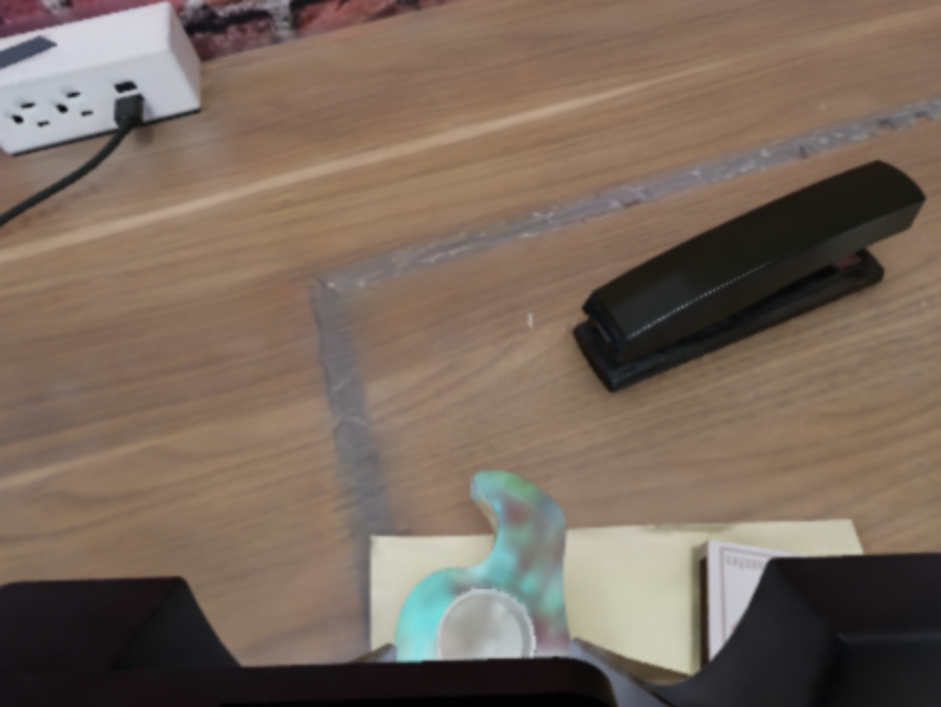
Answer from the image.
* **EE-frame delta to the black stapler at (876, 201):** 169 millimetres right; 114 millimetres up; 125 millimetres forward
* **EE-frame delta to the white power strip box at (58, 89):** 276 millimetres left; 173 millimetres up; 297 millimetres forward
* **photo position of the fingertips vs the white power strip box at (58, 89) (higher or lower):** lower
